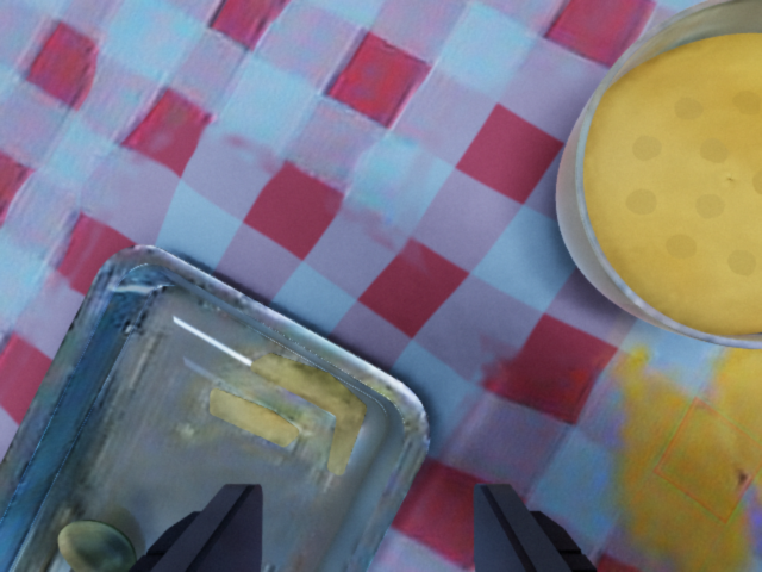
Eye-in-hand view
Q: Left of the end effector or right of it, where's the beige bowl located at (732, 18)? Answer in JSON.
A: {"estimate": "right"}
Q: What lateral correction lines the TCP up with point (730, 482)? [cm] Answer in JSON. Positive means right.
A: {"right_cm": 16.4}
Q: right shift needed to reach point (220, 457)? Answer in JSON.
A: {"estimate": false}
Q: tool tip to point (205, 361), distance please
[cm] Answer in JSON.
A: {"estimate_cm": 14.3}
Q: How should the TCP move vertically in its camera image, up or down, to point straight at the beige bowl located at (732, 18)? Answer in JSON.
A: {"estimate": "up"}
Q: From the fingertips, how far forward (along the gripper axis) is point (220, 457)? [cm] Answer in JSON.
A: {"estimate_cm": 10.7}
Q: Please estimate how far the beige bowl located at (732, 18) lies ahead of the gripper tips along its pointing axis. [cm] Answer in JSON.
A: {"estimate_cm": 4.4}
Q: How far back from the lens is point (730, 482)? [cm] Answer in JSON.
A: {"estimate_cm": 15.4}
